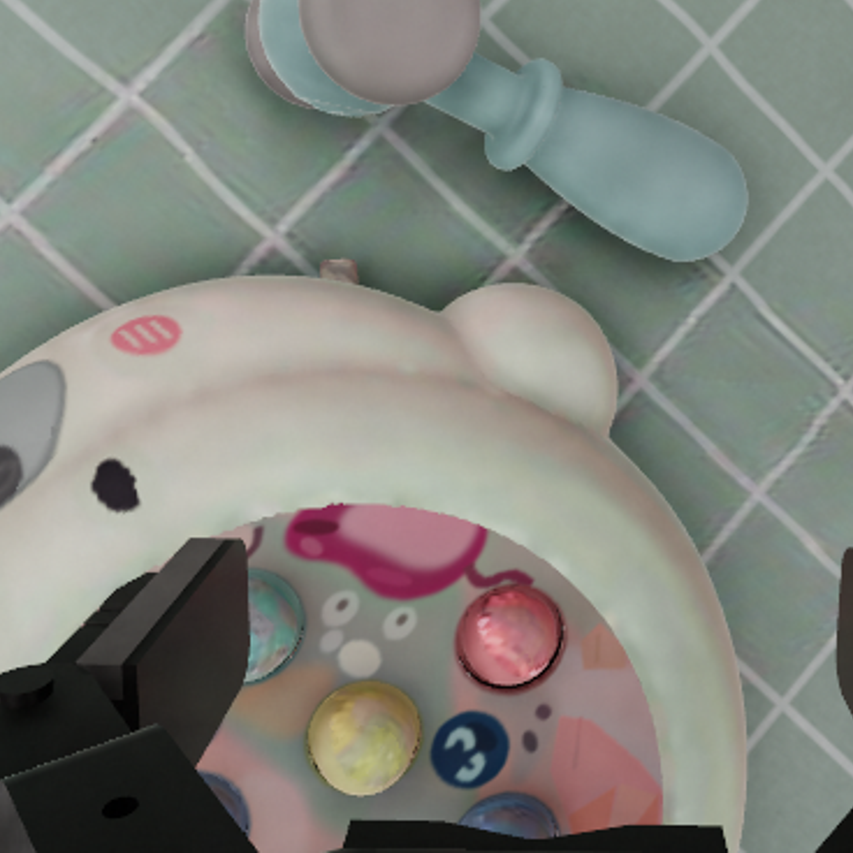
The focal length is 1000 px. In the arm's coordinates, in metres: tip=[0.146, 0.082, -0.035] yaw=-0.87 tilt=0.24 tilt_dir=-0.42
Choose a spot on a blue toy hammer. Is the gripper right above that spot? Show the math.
Blue toy hammer: pixel (362, 38)
Spot straight below the gripper: (482, 484)
Offset right in the picture ≈ -0.026 m
Offset up in the picture ≈ 0.086 m
Picture right, in the arm's axes = (cos(yaw), sin(yaw)) = (cos(-0.87), sin(-0.87)) = (0.645, -0.764)
Picture up, in the arm's axes = (-sin(yaw), cos(yaw)) = (0.764, 0.645)
Move = offset right × picture right + offset up × picture up = -0.026 × (0.645, -0.764) + 0.086 × (0.764, 0.645) = (0.049, 0.075) m
New position = tip + move = (0.146, 0.082) + (0.049, 0.075) = (0.195, 0.157) m
Distance to move = √(0.049² + 0.075²) = 0.090 m
Lined up (within 0.02 m)? 0.090 ≥ 0.02, so no
